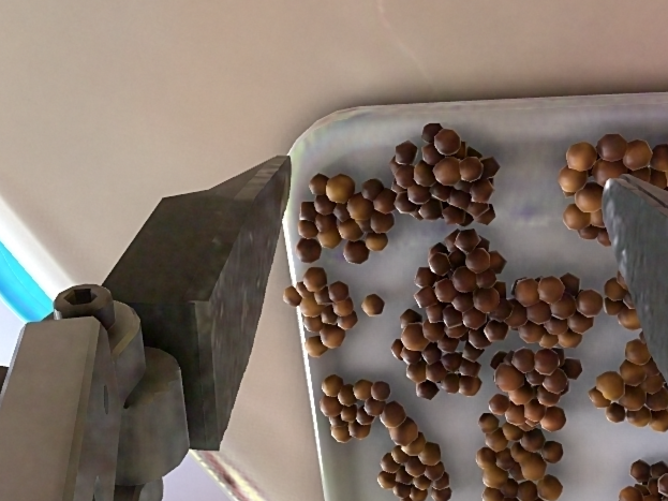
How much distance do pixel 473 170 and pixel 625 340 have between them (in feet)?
0.22

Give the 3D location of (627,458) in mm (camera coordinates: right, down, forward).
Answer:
(86, 60, 212)

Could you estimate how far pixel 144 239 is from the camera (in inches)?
3.56

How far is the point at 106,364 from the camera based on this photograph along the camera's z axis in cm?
6.1

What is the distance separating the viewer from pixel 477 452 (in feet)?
0.72

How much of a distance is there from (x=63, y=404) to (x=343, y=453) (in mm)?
193

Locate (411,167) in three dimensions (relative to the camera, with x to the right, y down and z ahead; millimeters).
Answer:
(19, -20, 183)

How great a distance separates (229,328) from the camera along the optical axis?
0.09m

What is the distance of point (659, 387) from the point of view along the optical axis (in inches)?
7.62

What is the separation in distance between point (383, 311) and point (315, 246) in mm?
28

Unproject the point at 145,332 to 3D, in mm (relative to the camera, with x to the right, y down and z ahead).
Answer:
(-20, 9, 80)

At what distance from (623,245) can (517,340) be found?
0.09 metres

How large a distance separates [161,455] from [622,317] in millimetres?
146

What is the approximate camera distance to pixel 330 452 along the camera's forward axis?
0.23 m

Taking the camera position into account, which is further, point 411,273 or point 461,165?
point 411,273

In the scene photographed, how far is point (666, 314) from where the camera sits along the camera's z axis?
0.10 metres

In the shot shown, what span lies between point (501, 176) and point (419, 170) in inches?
0.89

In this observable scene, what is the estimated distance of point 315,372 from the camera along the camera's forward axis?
0.22 metres

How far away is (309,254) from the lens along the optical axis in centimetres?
20.1

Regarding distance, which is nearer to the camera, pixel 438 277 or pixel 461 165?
pixel 461 165
